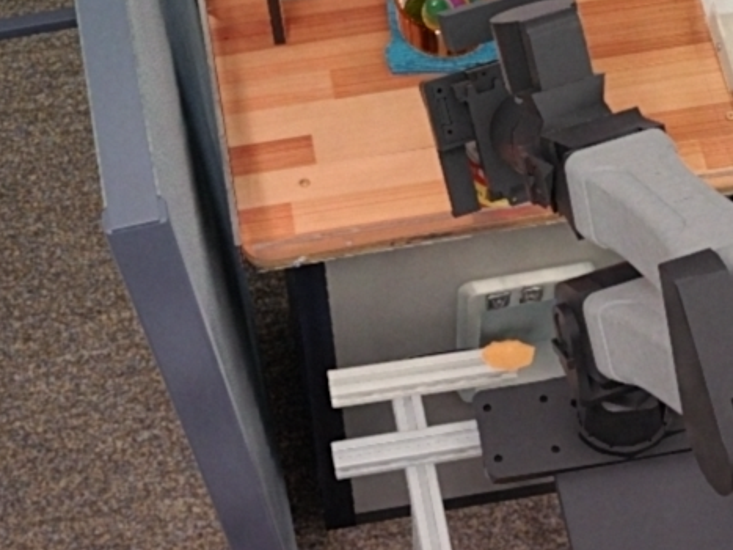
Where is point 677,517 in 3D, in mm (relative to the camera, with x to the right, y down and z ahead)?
(211, 164, 1309)

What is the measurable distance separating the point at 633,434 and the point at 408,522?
2.076ft

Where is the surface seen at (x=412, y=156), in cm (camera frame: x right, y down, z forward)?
(3.5, -9.1, 149.4)

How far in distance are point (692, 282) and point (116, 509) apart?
106.1 centimetres

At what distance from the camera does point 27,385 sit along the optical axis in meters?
2.006

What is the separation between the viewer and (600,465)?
1.329 metres

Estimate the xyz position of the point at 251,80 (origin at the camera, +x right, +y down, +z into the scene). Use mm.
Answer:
(-90, -153, 1538)

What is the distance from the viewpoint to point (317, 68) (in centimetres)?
154.3

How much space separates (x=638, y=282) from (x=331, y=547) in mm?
755

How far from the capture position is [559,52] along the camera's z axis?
4.002 ft

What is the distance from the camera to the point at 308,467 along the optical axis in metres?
1.944

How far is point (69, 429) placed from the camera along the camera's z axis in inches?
77.83

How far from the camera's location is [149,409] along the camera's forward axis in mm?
1986

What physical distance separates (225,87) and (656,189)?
53.6 centimetres

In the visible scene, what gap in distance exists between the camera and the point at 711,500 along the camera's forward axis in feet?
4.315

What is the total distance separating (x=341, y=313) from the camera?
156.5 cm

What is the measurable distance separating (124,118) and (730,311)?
1.394ft
